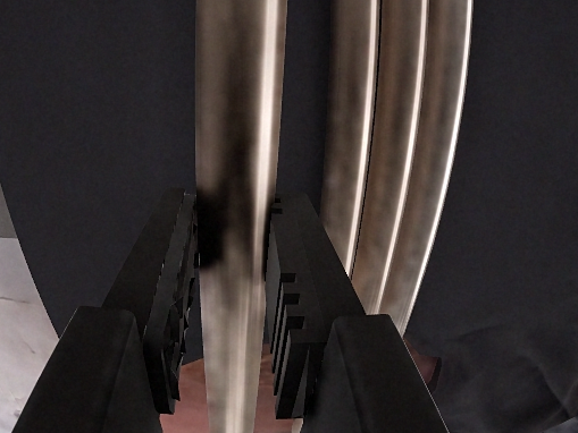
The point at [156, 107] is less than 2.3 inches from camera, true? (Y/N) N
Range to the point at [486, 344], in inches? Leave out the unit. 7.1
Now determine: the point at [417, 315] or the point at [165, 147], which is farther from the camera? point at [417, 315]
